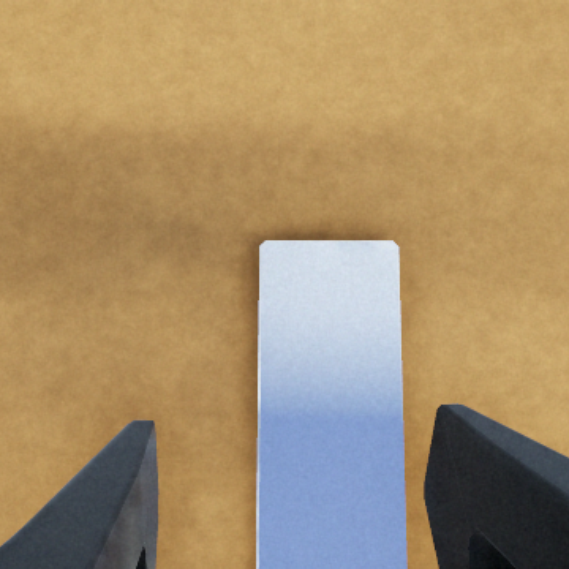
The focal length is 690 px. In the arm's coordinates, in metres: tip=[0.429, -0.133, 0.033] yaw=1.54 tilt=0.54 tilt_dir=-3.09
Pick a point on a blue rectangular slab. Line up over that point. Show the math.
Blue rectangular slab: at (321, 432)
Where the gripper would land: (282, 430)
Gap right in the picture: about 0.006 m
Gap up in the picture: about 0.000 m
Picture right, in the arm's axes = (cos(yaw), sin(yaw)) = (cos(1.54), sin(1.54)) = (0.031, 1.000)
Picture up, in the arm's axes = (-sin(yaw), cos(yaw)) = (-1.000, 0.031)
Move = gap right * picture right + gap up * picture up = 0.006 * (0.031, 1.000) + 0.000 * (-1.000, 0.031) = (0.000, 0.006) m
New position = tip + move = (0.429, -0.133) + (0.000, 0.006) = (0.429, -0.127) m
Length of the move = sqrt(0.000^2 + 0.006^2) = 0.006 m
Already lined up (within 0.02 m)? 0.006 < 0.02, so yes
